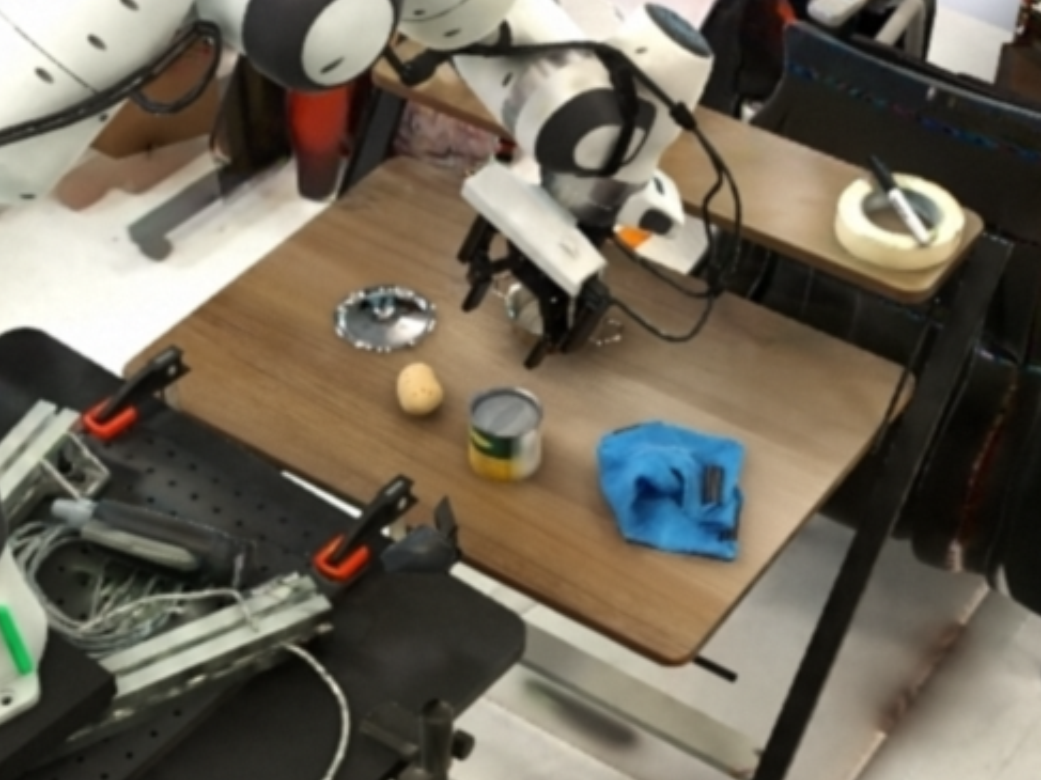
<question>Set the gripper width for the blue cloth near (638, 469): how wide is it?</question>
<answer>about 13 cm</answer>
